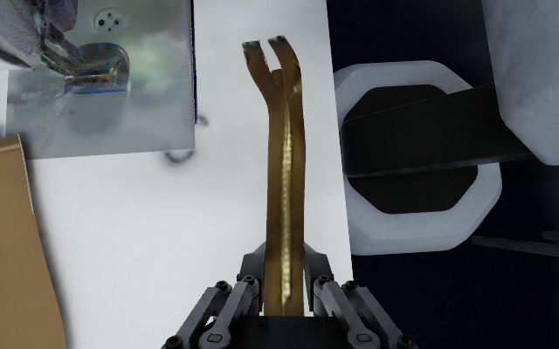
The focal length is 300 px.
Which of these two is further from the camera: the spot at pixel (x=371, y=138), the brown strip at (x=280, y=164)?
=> the spot at pixel (x=371, y=138)
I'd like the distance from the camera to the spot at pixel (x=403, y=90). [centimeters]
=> about 73.5 cm
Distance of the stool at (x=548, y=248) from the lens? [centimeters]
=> about 69.7 cm
